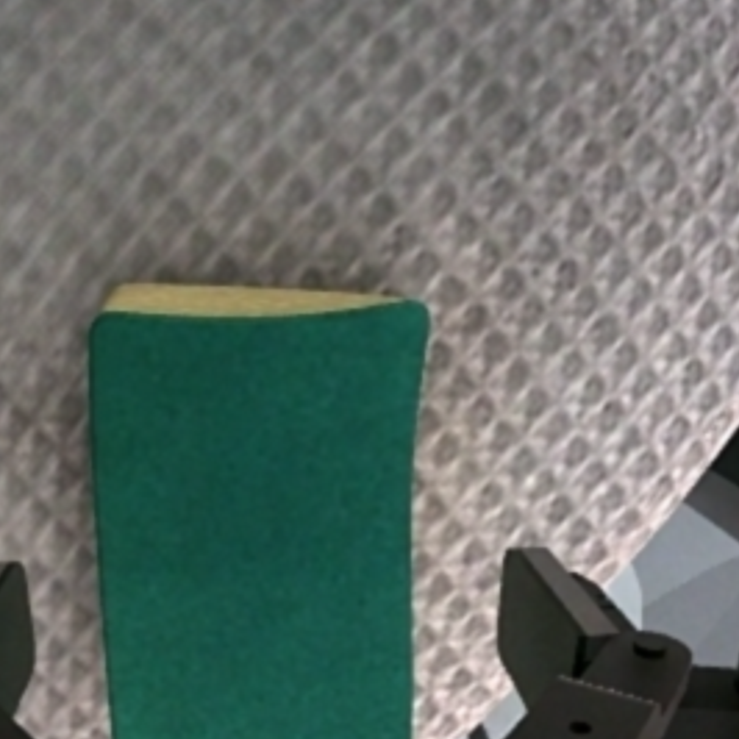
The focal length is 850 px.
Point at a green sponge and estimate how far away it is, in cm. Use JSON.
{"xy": [251, 590], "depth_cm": 16.2}
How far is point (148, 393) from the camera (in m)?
0.15
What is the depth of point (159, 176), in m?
0.17
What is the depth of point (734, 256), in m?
0.17
